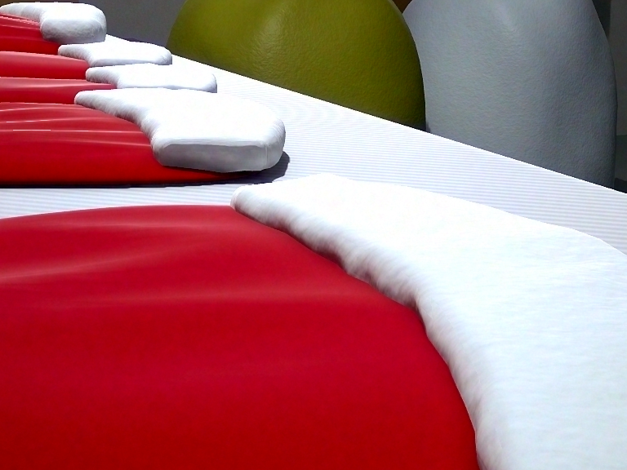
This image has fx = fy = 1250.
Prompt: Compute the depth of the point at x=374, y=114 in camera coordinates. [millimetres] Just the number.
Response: 2479

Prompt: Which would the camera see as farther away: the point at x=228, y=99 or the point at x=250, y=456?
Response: point at x=228, y=99

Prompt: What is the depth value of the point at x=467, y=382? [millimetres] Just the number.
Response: 211

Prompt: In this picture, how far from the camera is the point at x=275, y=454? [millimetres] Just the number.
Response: 187

